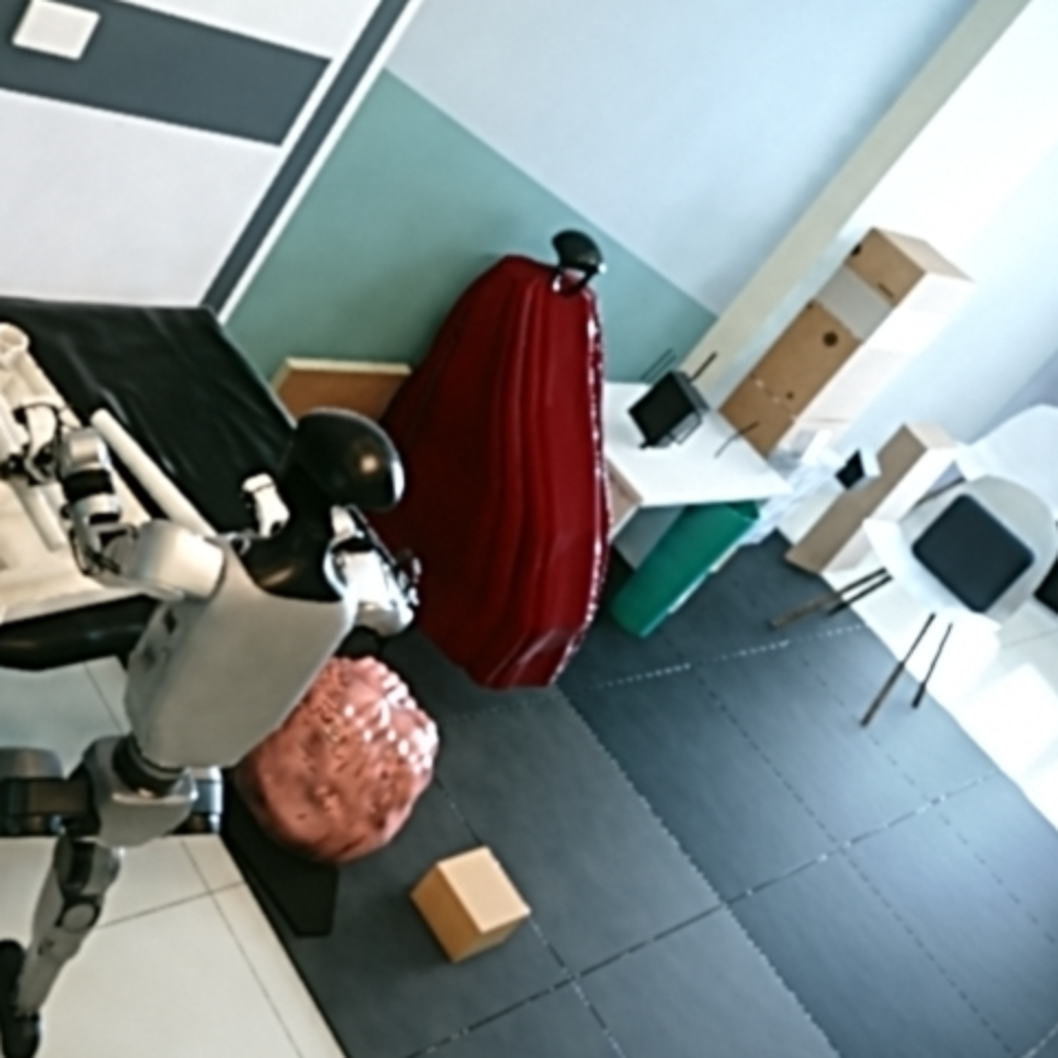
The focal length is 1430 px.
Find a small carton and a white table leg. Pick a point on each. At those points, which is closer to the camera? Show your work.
Small carton: at (462, 914), depth ≈ 285.7 cm
White table leg: at (172, 508), depth ≈ 222.7 cm
Compare the depths: 222.7 < 285.7
Closer: white table leg
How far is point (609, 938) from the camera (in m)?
3.175
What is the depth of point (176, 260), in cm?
278.9
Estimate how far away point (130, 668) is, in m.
1.706
